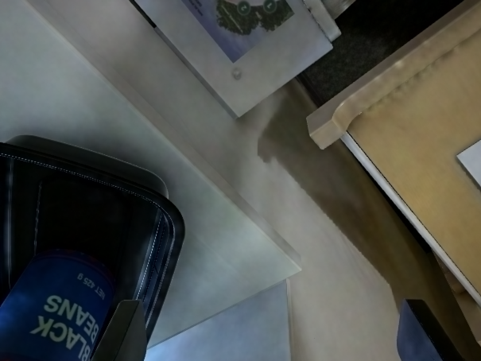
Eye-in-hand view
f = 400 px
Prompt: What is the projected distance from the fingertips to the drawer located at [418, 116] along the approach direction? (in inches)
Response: 8.3

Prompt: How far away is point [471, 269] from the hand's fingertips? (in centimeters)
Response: 37.7

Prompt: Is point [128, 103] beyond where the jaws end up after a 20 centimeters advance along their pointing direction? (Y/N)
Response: N

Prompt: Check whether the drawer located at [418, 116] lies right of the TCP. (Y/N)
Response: Y

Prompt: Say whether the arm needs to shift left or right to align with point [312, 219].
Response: right

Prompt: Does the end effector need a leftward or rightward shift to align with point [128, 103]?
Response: left

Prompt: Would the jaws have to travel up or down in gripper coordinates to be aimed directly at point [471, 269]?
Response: down

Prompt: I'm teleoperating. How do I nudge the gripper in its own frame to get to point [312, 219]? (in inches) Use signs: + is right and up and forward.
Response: [2.6, -4.2, 12.7]

